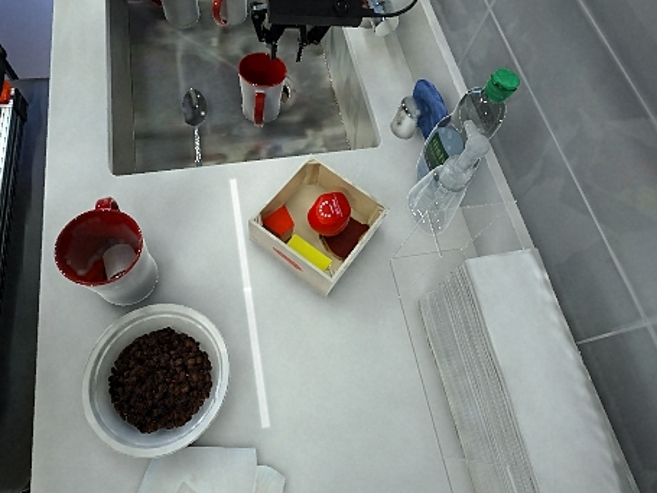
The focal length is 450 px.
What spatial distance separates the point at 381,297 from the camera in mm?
615

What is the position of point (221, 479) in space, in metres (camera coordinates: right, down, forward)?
(-0.120, 0.251, 0.506)

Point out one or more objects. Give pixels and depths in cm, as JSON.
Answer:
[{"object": "white bowl", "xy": [96, 383], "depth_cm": 48.1}, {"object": "clear holder", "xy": [461, 229], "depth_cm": 57.4}]

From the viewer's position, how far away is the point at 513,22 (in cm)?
52.3

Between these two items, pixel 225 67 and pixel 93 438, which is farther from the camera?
pixel 225 67

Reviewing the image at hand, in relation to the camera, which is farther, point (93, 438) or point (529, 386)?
point (93, 438)

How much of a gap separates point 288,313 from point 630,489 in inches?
14.96

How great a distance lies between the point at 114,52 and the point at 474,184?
25.66 inches

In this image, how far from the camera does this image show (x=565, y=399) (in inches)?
17.05

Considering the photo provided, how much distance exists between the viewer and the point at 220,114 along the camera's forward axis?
894 mm

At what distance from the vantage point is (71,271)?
0.475m

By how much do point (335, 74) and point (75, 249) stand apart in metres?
0.631

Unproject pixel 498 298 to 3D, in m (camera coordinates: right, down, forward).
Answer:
(0.166, 0.048, 0.459)

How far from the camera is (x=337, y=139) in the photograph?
2.971ft

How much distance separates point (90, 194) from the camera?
0.607 m

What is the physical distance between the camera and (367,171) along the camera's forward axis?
0.686 metres

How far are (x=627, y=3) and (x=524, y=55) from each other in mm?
135
